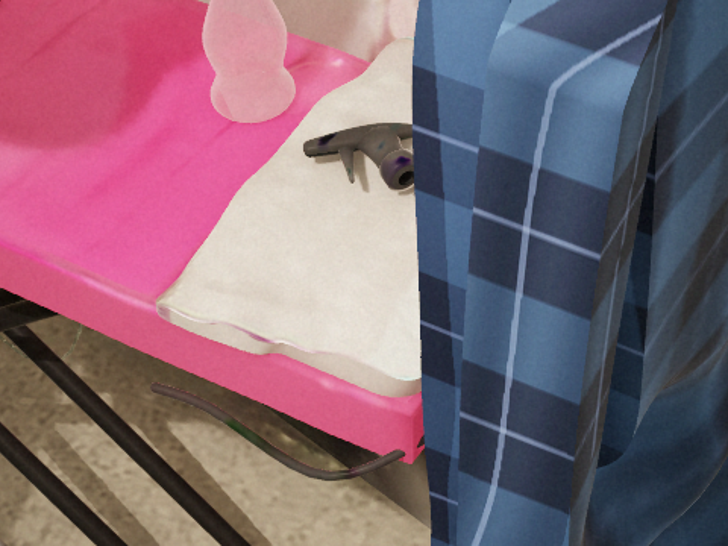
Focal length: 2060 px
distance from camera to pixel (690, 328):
1.075 m.
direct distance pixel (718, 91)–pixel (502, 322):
0.140 m.
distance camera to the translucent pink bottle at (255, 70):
1.608 m.
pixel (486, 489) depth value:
0.994 m.
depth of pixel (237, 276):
1.488 m.
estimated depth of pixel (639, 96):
0.818 m.
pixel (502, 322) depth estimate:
0.916 m.
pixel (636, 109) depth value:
0.821 m.
